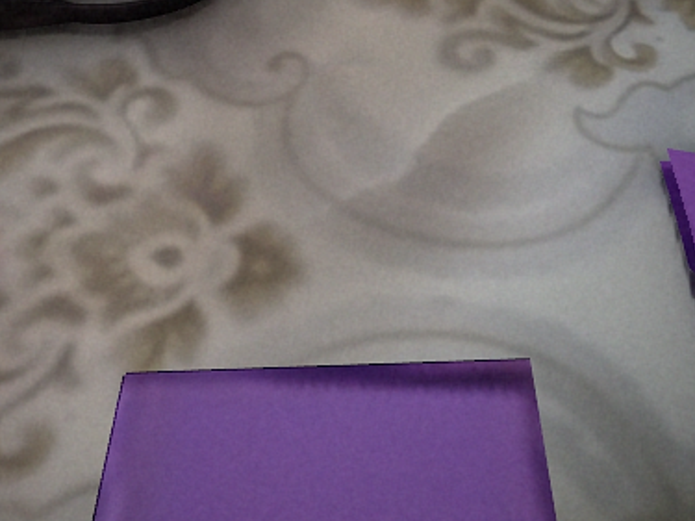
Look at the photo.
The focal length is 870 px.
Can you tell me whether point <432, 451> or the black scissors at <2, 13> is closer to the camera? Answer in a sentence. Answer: It looks like point <432, 451> is nearer.
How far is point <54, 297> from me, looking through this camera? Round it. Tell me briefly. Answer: Looks like 22 cm.
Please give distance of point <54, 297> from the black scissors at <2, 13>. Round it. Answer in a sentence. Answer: They're about 11 cm apart.
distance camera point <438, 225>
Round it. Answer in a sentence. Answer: I'd estimate 24 cm.
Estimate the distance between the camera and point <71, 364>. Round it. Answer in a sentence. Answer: The depth is 21 cm.
